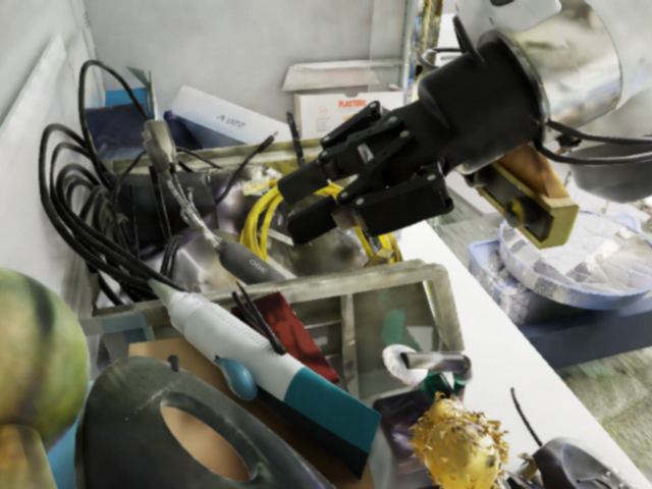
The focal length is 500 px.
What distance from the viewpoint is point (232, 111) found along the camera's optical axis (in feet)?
1.881

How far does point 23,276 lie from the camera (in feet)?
0.419

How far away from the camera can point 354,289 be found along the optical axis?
0.306 m

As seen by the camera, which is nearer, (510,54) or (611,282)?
(510,54)

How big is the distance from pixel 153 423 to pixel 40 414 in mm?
41

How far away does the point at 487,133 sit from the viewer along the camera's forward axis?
31.9 centimetres

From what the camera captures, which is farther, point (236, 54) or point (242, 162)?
point (236, 54)

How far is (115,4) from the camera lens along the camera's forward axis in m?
0.554

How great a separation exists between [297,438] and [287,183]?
211mm

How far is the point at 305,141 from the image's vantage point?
18.41 inches

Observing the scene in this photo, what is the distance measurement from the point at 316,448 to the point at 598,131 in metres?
0.338

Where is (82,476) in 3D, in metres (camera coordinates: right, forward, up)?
(-0.059, 0.118, -0.056)

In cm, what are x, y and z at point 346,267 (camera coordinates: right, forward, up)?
(1.9, 45.7, -2.1)

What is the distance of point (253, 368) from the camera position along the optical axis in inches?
8.76

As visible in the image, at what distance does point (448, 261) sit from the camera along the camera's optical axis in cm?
61.0

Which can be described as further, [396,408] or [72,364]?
[396,408]

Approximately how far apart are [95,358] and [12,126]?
0.520 ft
